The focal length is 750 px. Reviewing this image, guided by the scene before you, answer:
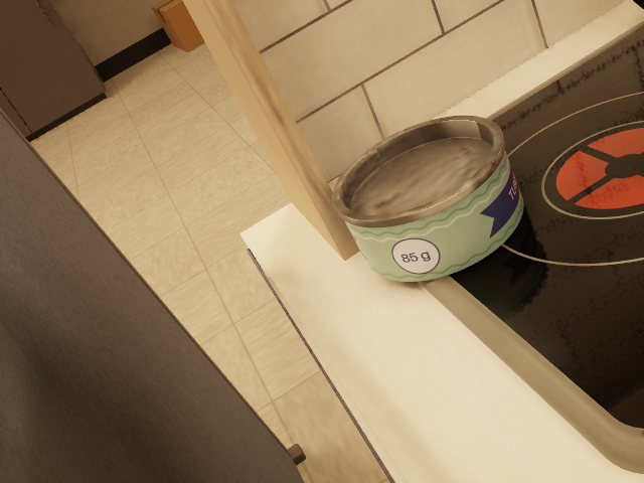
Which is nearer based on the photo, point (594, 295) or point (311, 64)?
point (594, 295)

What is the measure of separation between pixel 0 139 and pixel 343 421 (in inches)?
28.04

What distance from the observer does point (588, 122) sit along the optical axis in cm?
30.6

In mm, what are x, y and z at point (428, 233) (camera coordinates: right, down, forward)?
(36, -3, 254)

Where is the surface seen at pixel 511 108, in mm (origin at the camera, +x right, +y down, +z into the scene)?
(87, -61, 344)

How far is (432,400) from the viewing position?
0.740ft

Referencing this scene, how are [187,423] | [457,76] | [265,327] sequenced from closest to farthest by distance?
1. [457,76]
2. [187,423]
3. [265,327]

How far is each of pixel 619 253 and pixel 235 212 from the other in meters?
1.87

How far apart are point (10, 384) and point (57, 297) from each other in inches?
7.73

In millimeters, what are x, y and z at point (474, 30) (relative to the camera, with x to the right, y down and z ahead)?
(76, -105, 372)

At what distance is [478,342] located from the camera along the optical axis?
0.777ft

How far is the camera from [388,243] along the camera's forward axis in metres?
0.26

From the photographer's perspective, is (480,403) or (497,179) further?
(497,179)

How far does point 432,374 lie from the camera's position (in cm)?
23.4

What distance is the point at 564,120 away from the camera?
1.034 feet

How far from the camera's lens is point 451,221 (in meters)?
0.25

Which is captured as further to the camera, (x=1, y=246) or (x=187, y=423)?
(x=187, y=423)

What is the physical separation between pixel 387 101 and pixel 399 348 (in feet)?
0.52

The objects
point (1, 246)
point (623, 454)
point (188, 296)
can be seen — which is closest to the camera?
point (623, 454)

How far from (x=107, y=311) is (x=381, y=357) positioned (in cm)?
52.4

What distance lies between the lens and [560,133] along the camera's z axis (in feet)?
1.01

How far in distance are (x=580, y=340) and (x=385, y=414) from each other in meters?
0.06

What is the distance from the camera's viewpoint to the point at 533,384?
21.0 centimetres
